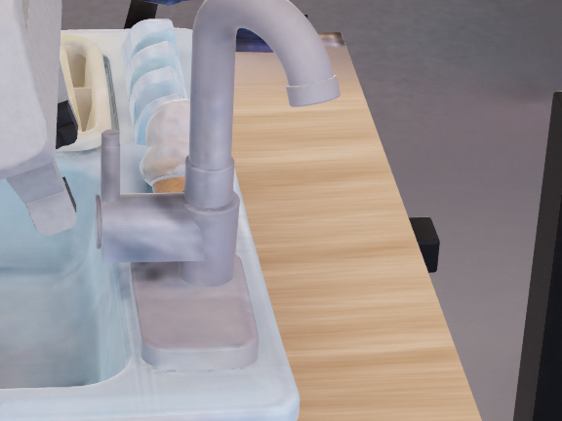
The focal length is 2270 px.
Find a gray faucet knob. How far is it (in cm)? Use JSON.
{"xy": [109, 184], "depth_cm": 100.6}
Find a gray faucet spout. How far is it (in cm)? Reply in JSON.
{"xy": [204, 134], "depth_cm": 98.9}
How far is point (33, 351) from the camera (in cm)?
110.7
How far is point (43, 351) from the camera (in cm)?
110.7
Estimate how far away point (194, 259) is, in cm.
101.8
